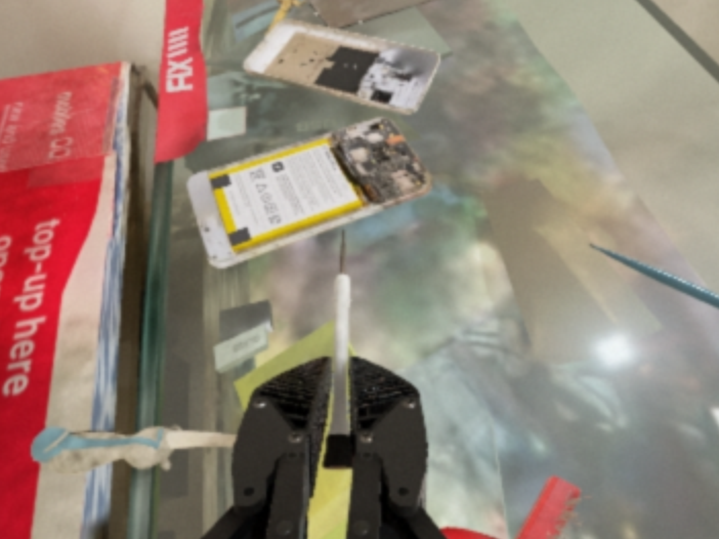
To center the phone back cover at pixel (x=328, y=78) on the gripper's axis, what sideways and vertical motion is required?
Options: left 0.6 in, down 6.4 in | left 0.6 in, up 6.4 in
left 0.6 in, up 6.4 in
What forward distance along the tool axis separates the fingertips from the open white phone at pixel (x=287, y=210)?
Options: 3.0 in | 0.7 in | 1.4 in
3.0 in
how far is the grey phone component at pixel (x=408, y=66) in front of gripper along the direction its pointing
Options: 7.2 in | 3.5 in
7.2 in
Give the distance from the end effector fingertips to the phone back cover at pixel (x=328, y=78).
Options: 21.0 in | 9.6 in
9.6 in
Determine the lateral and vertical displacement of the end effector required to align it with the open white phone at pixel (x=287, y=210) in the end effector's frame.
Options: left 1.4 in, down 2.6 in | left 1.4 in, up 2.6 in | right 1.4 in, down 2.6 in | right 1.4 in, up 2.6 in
left 1.4 in, up 2.6 in
